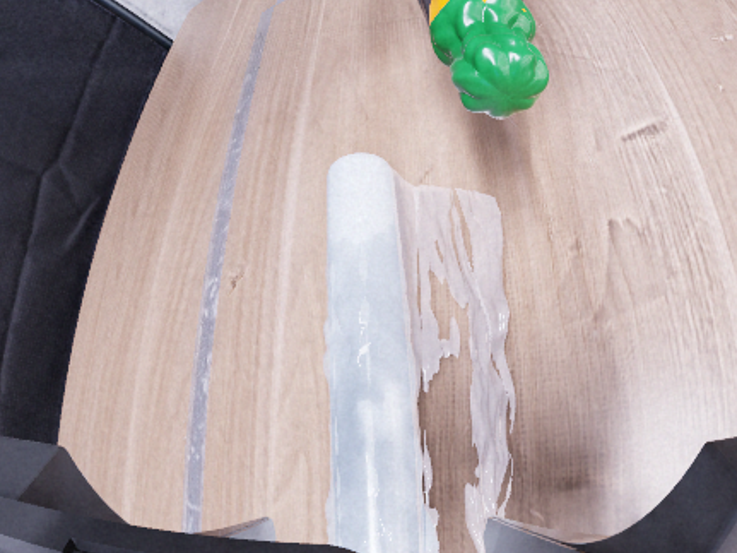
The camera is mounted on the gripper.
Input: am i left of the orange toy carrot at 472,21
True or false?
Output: true
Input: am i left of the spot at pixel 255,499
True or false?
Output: false
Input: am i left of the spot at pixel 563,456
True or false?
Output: true
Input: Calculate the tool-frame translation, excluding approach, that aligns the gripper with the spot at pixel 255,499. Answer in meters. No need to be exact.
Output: 0.08 meters left / 0.10 meters down
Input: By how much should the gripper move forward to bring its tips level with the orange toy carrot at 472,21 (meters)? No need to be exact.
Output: 0.06 meters
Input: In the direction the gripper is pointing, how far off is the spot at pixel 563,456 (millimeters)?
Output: 52 millimeters
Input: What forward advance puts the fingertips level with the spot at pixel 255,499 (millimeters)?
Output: 101 millimeters
